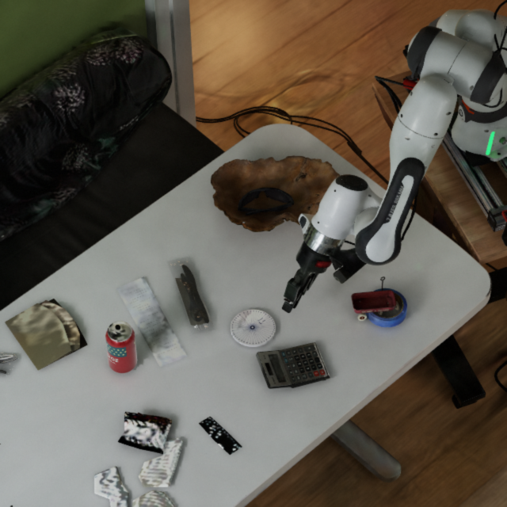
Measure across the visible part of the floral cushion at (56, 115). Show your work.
Physical size ≈ 30.4 cm
Endpoints: (29, 78), (99, 172)
Size in the image = √((99 - 29)² + (172 - 78)²) = 117 px
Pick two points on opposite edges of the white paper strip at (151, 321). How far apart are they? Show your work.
Physical size ≈ 6.9 cm
Endpoints: (139, 329), (164, 315)
Size in the image = √((164 - 139)² + (329 - 315)²) = 29 px
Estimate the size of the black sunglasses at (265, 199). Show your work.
Physical size ≈ 13.0 cm
Endpoints: (238, 203), (291, 196)
Size in the image = √((291 - 238)² + (203 - 196)²) = 53 px
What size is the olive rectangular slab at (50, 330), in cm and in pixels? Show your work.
Physical size ≈ 13.2 cm
Endpoints: (22, 347), (71, 318)
Size in the image = √((71 - 22)² + (347 - 318)²) = 57 px
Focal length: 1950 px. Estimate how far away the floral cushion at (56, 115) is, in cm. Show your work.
Depth = focal length · physical size / size in the image = 1950 · 30.4 / 117 = 506.7 cm
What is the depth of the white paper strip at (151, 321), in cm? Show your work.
Depth = focal length · physical size / size in the image = 1950 · 6.9 / 29 = 464.0 cm
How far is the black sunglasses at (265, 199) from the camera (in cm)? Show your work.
Depth = focal length · physical size / size in the image = 1950 · 13.0 / 53 = 478.3 cm
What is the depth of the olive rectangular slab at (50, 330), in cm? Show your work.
Depth = focal length · physical size / size in the image = 1950 · 13.2 / 57 = 451.6 cm
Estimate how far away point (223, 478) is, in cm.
422.2
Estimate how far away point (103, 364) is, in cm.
441.6
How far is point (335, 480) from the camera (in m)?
5.078
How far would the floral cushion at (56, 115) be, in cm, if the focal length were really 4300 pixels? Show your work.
Depth = focal length · physical size / size in the image = 4300 · 30.4 / 117 = 1117.3 cm
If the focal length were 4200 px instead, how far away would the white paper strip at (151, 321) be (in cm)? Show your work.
Depth = focal length · physical size / size in the image = 4200 · 6.9 / 29 = 999.3 cm
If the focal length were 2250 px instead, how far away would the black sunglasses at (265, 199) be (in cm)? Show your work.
Depth = focal length · physical size / size in the image = 2250 · 13.0 / 53 = 551.9 cm
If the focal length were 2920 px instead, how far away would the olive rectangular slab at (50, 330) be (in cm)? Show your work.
Depth = focal length · physical size / size in the image = 2920 · 13.2 / 57 = 676.2 cm
